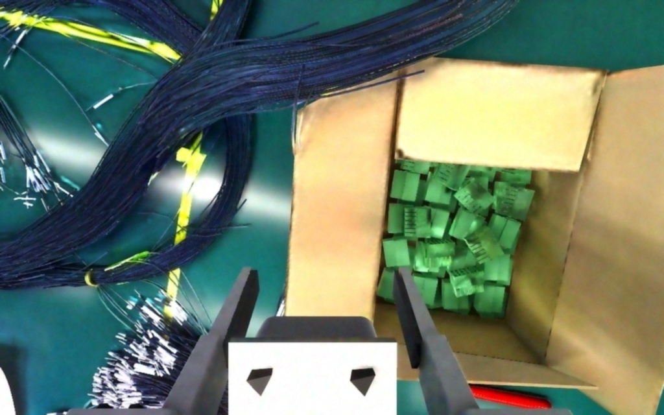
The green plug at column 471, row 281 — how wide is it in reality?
2.7 centimetres
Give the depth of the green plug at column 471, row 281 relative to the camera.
28.3 centimetres
